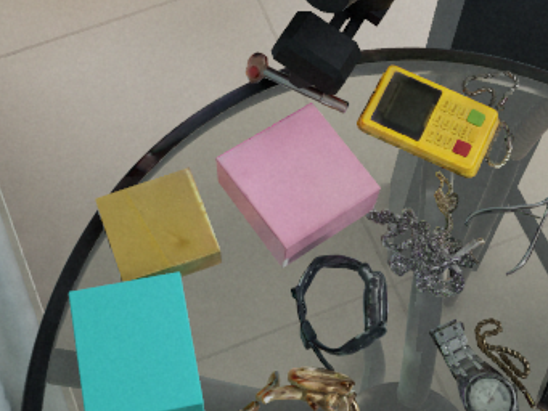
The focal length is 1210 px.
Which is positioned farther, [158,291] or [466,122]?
[466,122]

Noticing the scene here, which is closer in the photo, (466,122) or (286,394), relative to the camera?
(286,394)

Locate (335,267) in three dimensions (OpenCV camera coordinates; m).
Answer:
(0.052, 0.052, 1.032)

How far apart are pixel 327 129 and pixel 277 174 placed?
0.199 ft

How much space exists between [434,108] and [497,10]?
0.650ft

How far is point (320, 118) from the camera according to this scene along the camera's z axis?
3.407ft

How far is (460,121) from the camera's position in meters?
1.075

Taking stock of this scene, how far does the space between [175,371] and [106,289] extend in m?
0.086

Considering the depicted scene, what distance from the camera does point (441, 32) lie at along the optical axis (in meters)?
1.393

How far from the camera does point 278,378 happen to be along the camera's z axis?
3.194 ft

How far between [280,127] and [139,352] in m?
0.229

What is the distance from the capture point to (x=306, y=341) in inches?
38.81

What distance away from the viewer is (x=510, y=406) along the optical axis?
97.0cm

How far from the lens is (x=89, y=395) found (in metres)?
0.926

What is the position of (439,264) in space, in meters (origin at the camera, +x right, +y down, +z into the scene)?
(0.141, 0.050, 1.033)

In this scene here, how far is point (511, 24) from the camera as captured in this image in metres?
1.241
